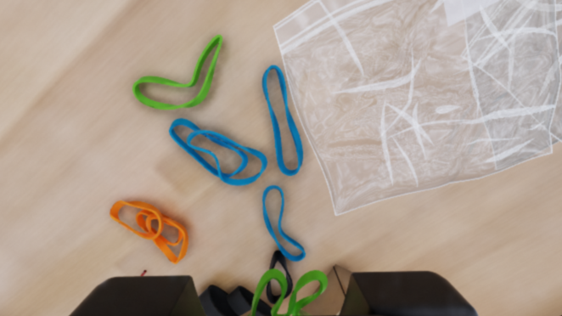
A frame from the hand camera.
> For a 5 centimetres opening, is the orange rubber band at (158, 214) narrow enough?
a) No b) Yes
b)
